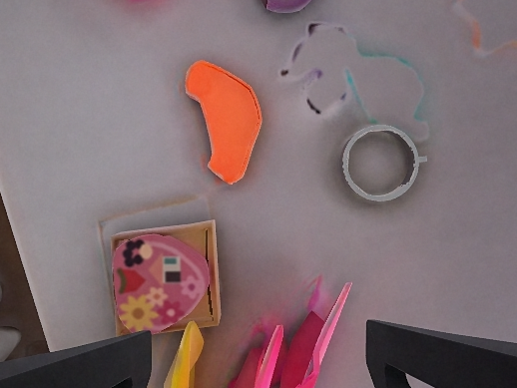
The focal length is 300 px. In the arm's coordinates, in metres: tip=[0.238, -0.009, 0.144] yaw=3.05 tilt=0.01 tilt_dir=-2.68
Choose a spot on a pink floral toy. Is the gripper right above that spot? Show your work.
Pink floral toy: at (172, 257)
Where the gripper would land: (258, 270)
Error right in the picture ≈ -0.045 m
Error up in the picture ≈ 0.011 m
Picture right, in the arm's axes = (cos(yaw), sin(yaw)) = (cos(3.05), sin(3.05)) = (-0.996, 0.091)
Picture up, in the arm's axes = (-sin(yaw), cos(yaw)) = (-0.091, -0.996)
Move = error right * picture right + error up * picture up = -0.045 * (-0.996, 0.091) + 0.011 * (-0.091, -0.996) = (0.044, -0.015) m
New position = tip + move = (0.238, -0.009) + (0.044, -0.015) = (0.282, -0.024) m
Distance to move = sqrt(0.044^2 + (-0.015)^2) = 0.046 m
Lined up (within 0.02 m)? 0.046 >= 0.02, so no
